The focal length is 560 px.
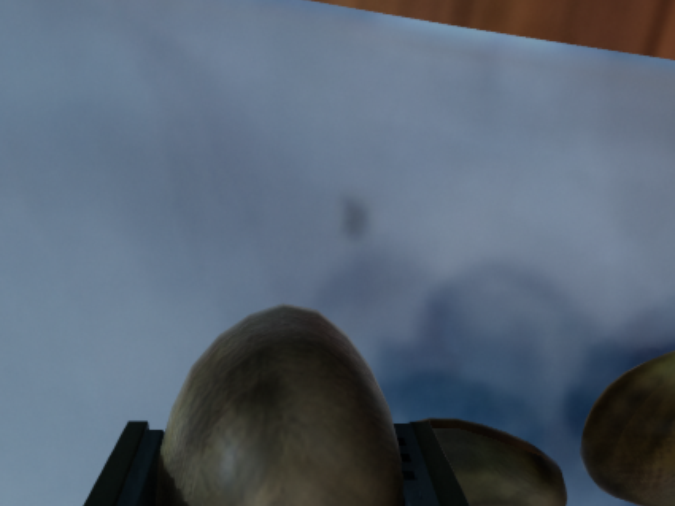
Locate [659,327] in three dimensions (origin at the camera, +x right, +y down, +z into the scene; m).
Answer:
(0.085, 0.020, 0.158)

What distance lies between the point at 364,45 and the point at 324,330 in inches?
2.88

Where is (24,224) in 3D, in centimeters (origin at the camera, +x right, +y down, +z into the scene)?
(-7.9, -0.7, 13.6)

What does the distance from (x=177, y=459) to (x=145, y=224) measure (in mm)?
71

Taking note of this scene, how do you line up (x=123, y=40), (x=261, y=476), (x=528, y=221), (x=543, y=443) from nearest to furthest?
(x=261, y=476)
(x=123, y=40)
(x=528, y=221)
(x=543, y=443)

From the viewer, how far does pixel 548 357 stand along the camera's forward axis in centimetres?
15.8

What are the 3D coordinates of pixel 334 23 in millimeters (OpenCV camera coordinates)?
(-1, -51, 128)

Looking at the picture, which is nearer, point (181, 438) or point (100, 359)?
point (181, 438)

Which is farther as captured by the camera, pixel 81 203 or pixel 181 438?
pixel 81 203

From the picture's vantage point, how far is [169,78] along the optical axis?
0.128m

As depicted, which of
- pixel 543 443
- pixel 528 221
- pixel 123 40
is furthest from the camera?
pixel 543 443

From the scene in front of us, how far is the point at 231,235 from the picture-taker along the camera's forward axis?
14.1cm

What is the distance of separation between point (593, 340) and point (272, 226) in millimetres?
91

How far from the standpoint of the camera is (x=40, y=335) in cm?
14.6

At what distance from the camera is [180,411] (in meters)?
0.086

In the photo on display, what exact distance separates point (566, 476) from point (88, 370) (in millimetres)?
141

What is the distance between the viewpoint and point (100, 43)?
12.5 centimetres

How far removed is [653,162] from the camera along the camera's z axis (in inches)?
5.64

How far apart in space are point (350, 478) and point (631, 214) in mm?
106

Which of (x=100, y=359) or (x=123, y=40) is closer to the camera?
(x=123, y=40)

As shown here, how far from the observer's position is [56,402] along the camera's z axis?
6.00 inches

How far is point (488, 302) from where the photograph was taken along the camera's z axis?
0.152 meters
